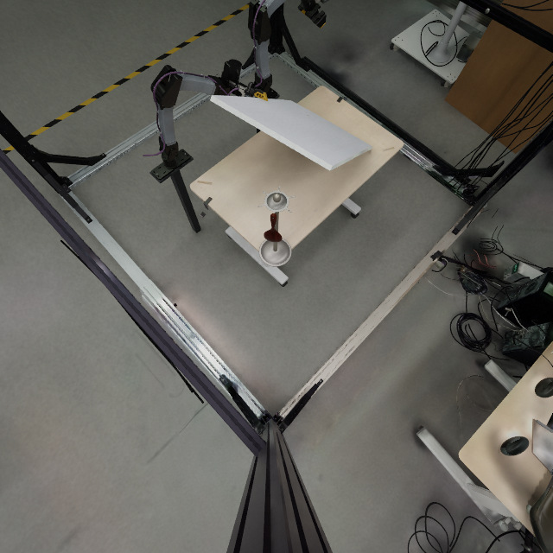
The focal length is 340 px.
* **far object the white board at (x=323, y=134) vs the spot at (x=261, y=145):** the spot at (x=261, y=145)
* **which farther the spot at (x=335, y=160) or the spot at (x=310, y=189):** the spot at (x=310, y=189)
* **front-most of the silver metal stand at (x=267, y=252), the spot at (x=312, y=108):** the silver metal stand at (x=267, y=252)
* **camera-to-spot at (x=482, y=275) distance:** 2.19 m
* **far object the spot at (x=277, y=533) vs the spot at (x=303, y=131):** the spot at (x=303, y=131)
